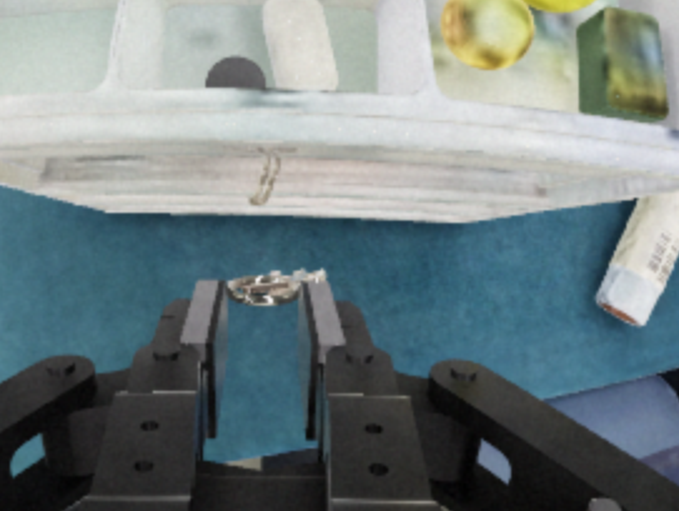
The off-white rounded slab seen at column 284, row 28 — depth?
A) 16.3 cm B) 24.6 cm

A

What is the distance between the camera and the long white cylinder seen at column 632, row 291?
A) 9.5 cm B) 18.5 cm C) 36.2 cm

C

Is the point at column 534, row 464 nearer to the camera than the small yellow toy seen at column 497, row 21, or the other way round?
A) the point at column 534, row 464 B) the small yellow toy seen at column 497, row 21

A

Between the point at column 607, row 141 and the point at column 156, row 6, which is at greater depth?
A) the point at column 607, row 141 B) the point at column 156, row 6

B

Camera distance of the silver keys seen at column 266, row 281?
A) 27.3 cm B) 16.3 cm

B

